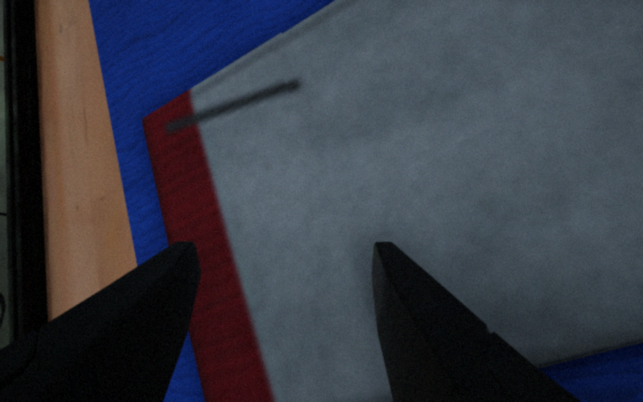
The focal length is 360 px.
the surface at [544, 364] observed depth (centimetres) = 11.1
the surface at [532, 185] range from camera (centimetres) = 11.5
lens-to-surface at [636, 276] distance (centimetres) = 10.2
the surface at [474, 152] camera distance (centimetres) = 12.3
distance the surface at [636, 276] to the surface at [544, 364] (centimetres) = 3.7
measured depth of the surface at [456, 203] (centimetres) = 12.2
